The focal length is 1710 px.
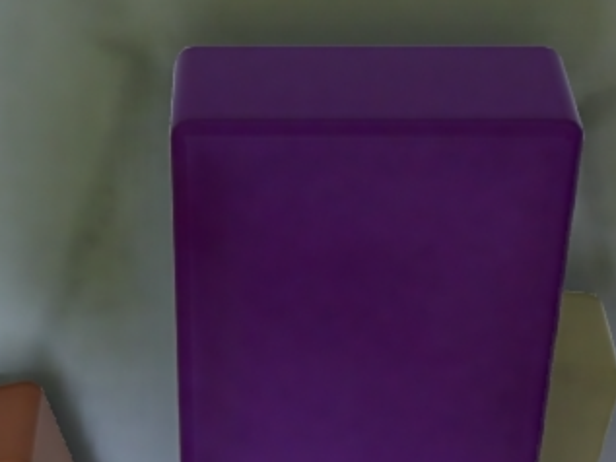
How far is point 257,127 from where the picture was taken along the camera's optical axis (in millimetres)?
120

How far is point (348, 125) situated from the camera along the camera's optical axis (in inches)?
4.74

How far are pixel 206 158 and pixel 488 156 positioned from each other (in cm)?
2.0

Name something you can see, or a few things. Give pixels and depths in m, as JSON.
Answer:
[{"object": "purple block", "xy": [393, 391], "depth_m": 0.133}]

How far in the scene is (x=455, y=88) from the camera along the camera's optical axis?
12.5cm

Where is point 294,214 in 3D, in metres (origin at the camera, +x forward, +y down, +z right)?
(0.124, -0.001, -0.001)

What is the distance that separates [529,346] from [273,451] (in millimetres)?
22

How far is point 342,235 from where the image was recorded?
0.410 feet

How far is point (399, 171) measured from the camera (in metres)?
0.122

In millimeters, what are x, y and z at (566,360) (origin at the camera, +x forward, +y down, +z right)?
(149, 11, 23)

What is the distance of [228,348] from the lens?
131 mm

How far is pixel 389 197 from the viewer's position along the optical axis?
123 millimetres

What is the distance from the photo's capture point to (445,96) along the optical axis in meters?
0.124
